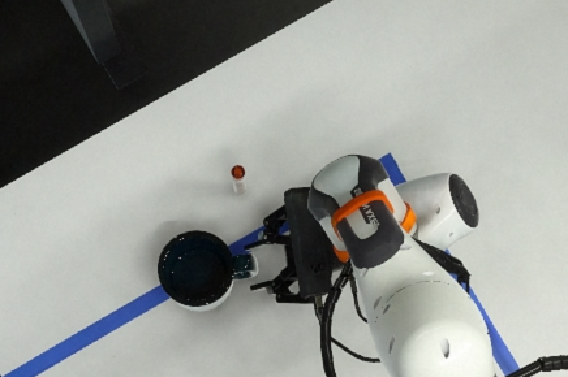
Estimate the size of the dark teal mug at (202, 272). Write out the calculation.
Physical size ≈ 10.7 cm
Edges: (161, 251), (231, 288)
Size in the image = √((231 − 161)² + (288 − 251)²) = 79 px
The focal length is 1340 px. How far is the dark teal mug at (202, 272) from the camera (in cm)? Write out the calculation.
Distance = focal length × physical size / size in the image = 1340 × 10.7 / 79 = 181.5 cm
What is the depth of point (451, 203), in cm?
157.3
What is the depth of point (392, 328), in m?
1.281
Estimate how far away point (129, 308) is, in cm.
188.4
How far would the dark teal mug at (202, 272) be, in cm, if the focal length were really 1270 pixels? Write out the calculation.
Distance = focal length × physical size / size in the image = 1270 × 10.7 / 79 = 172.0 cm
